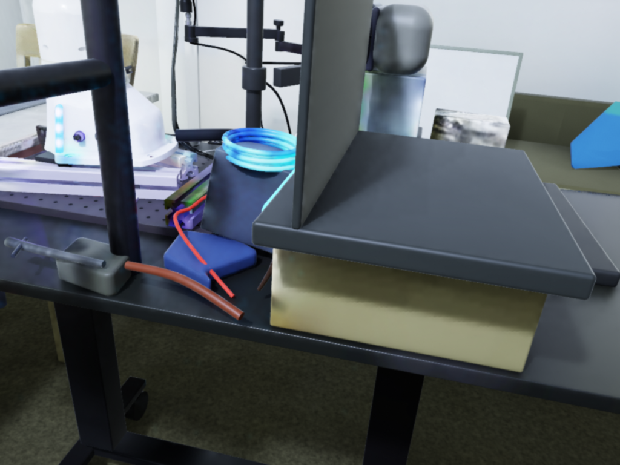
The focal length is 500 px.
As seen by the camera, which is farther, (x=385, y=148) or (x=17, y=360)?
(x=17, y=360)

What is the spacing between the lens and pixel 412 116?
0.76 meters

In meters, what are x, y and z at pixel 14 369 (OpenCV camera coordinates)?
(-0.859, 0.398, 1.470)

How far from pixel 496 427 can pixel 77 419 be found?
106.8 centimetres

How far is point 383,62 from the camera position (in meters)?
0.72

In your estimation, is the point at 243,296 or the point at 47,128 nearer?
the point at 243,296

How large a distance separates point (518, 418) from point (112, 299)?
4.165ft

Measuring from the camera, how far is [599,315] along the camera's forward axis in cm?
59.2

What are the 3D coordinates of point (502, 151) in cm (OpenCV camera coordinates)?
(25.8, -10.9, 67.6)

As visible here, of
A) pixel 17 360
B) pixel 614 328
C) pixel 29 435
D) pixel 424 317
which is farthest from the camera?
pixel 17 360

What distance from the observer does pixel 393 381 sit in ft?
2.85

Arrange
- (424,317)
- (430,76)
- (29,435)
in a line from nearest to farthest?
(424,317), (29,435), (430,76)

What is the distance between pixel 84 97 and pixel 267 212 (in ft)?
1.54

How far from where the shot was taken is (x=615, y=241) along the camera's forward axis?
785mm

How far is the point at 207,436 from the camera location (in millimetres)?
1299

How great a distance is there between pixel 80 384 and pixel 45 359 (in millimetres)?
568

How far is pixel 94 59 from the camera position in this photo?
1.601 feet

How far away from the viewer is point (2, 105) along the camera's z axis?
1.320 feet

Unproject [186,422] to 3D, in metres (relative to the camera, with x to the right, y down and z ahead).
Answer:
(-0.326, 0.502, 1.335)

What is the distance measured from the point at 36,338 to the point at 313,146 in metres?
1.52

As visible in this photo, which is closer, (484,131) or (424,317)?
(424,317)

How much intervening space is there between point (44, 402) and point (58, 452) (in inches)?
7.42

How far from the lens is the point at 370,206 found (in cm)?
47.0
